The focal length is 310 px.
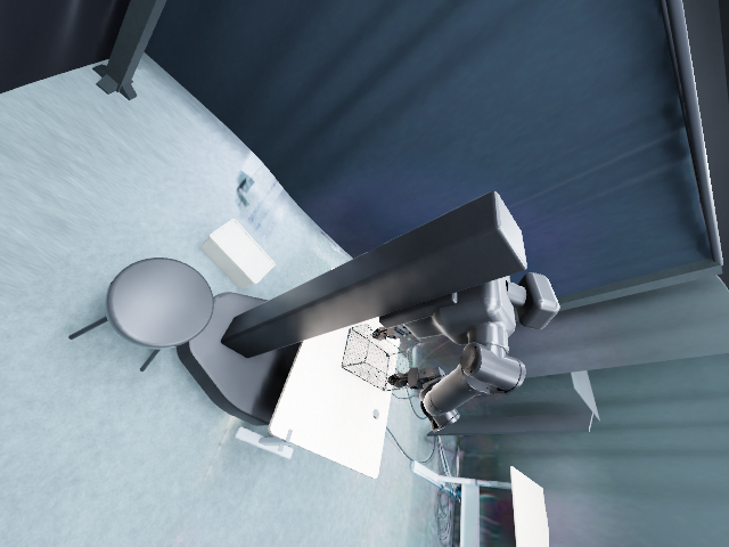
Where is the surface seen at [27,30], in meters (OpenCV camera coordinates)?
(-1.273, -0.922, 1.248)

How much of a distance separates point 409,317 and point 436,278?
179 mm

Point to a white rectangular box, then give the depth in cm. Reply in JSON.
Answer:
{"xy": [236, 261], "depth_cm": 174.8}

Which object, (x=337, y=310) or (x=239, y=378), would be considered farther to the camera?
(x=239, y=378)

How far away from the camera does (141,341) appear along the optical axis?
1102mm

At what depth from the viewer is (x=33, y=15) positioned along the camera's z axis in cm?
121.5

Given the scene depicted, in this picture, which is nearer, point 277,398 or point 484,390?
point 484,390

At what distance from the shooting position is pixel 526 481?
2.196 meters

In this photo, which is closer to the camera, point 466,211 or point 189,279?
point 466,211

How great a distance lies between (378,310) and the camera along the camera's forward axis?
0.989 meters

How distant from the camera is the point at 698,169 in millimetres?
1382

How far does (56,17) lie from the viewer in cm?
128.4

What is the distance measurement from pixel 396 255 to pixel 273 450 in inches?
54.85

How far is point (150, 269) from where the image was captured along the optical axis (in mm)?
1188

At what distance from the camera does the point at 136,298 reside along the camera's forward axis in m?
1.125

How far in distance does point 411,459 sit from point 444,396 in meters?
1.954

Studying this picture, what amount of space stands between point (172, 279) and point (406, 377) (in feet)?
3.401

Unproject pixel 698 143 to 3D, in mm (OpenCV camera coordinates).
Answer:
(1449, -562, 1305)
